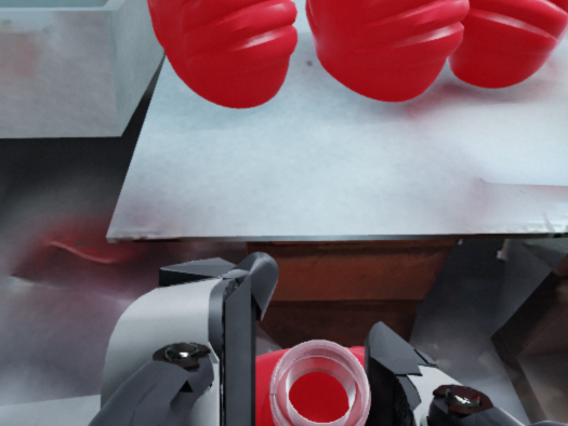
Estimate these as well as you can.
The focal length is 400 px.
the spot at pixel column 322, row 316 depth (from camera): 275 mm
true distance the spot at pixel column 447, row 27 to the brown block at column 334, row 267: 173 mm
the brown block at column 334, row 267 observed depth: 248 mm
